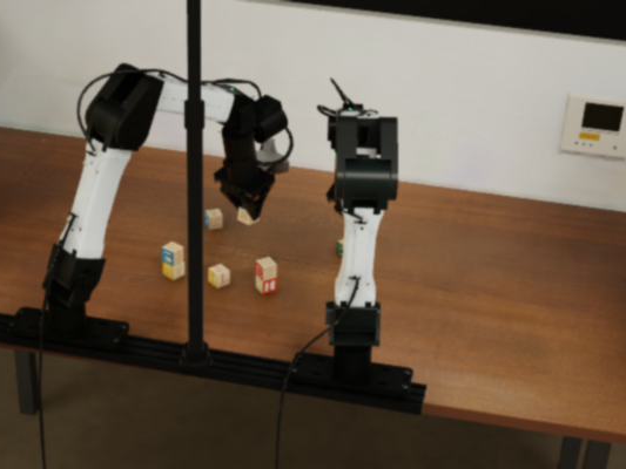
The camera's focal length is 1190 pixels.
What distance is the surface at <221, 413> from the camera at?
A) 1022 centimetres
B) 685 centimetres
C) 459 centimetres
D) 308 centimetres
D
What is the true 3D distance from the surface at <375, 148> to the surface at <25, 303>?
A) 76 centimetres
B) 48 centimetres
A
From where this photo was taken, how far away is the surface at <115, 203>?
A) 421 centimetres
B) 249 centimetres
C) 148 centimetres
B
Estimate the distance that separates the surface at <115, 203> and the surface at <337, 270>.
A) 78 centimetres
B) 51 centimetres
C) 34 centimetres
B
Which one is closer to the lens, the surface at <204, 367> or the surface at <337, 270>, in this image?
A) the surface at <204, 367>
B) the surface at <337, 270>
A
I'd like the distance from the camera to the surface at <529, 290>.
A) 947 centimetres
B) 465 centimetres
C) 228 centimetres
C
